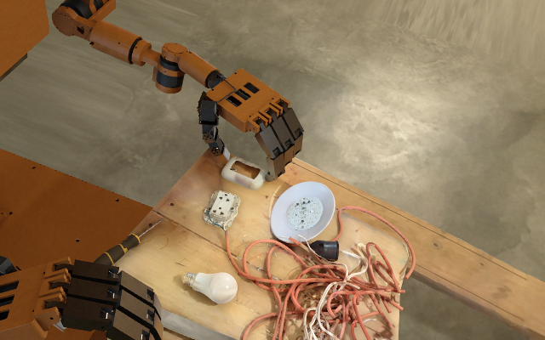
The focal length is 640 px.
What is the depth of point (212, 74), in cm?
144.3
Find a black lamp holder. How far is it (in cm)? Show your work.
Location: (320, 248)
Edge pixels: (311, 249), (338, 250)
Apparent span = √((338 - 311)² + (250 - 249)²) = 27 px
Real span ≈ 5.5 cm
Depth = focal length × real span / apparent span = 640 × 5.5 / 27 = 130.4 cm
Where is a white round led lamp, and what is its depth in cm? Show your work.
Location: (300, 212)
Edge pixels: (276, 237), (327, 187)
Apparent span = √((327 - 276)² + (237 - 187)²) = 71 px
Real span ≈ 15.4 cm
Depth = focal length × real span / apparent span = 640 × 15.4 / 71 = 138.8 cm
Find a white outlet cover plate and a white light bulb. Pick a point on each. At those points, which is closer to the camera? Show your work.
White outlet cover plate: at (258, 183), depth ≈ 143.8 cm
White light bulb: at (221, 293), depth ≈ 119.9 cm
Compare the depths: 119.9 < 143.8
Closer: white light bulb
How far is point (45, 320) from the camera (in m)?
0.845
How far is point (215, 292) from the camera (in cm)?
120.1
